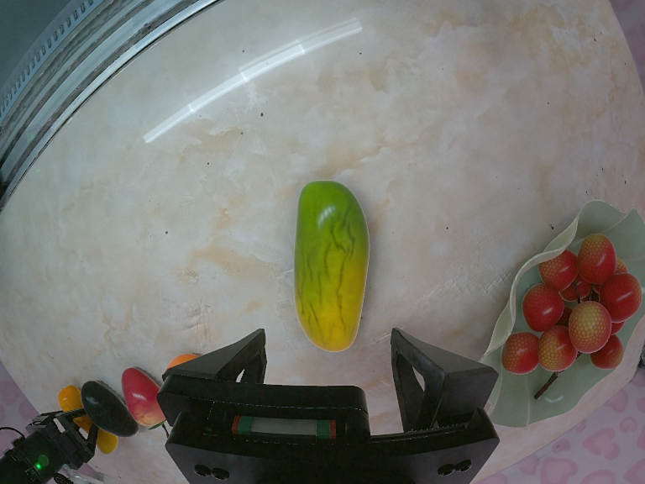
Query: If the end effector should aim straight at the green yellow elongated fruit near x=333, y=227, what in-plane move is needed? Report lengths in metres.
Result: right by 0.003 m; up by 0.061 m
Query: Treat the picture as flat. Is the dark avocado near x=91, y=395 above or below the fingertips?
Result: below
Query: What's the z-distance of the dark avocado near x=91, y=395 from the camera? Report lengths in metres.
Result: 0.237 m
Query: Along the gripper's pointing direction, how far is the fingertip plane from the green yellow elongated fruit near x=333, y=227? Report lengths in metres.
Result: 0.025 m
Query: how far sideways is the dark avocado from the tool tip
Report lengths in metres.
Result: left by 0.277 m
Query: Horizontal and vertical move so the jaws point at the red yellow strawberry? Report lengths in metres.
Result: left by 0.190 m; down by 0.121 m
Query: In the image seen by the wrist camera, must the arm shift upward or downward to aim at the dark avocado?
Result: down
